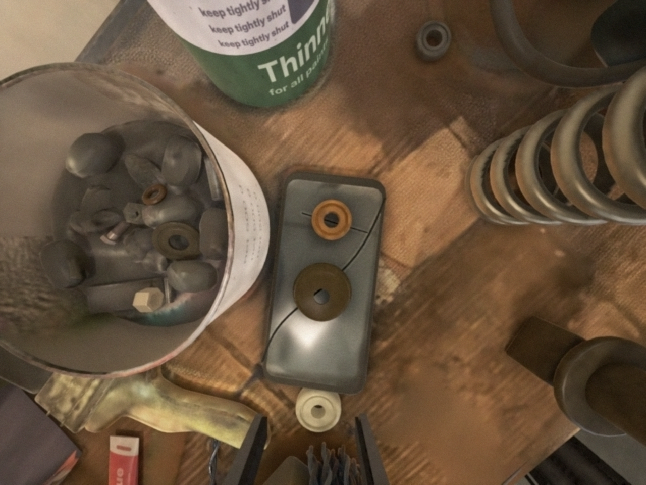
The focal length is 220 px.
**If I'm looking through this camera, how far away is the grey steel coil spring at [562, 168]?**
~98 mm

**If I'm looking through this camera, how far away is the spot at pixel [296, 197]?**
~159 mm

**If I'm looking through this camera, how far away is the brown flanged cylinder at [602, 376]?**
~121 mm

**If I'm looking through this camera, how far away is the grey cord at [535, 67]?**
~108 mm

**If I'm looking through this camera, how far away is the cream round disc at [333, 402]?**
~171 mm

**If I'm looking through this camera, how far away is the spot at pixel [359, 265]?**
~161 mm

